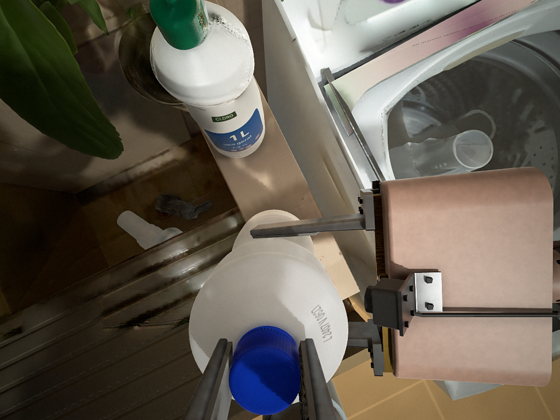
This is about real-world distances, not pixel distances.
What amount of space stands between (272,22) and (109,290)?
1.628 feet

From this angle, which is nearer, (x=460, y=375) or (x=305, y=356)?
(x=305, y=356)

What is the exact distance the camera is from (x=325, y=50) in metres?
0.415

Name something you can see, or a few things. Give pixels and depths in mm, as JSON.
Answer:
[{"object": "crumpled cloth", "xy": [186, 208], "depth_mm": 829}, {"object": "blue bottle cap", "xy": [256, 379], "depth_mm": 128}, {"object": "white bottle", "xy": [221, 88], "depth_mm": 215}]

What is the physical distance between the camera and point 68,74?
0.150 meters

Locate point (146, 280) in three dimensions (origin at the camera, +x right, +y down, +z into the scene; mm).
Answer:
(-222, 118, 509)

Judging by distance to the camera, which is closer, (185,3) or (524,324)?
(185,3)

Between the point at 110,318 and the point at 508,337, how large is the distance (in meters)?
0.518

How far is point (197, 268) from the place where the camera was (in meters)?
0.502

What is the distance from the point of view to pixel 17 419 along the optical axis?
0.446m

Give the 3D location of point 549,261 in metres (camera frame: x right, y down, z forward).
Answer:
(0.166, 0.032, 0.188)

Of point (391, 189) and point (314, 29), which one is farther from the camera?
point (314, 29)

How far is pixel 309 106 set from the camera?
1.453ft

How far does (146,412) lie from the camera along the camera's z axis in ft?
1.362

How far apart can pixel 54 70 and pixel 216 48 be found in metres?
0.090

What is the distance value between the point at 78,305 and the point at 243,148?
40.8 cm

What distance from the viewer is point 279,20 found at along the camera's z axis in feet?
1.309

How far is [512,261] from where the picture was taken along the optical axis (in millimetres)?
192
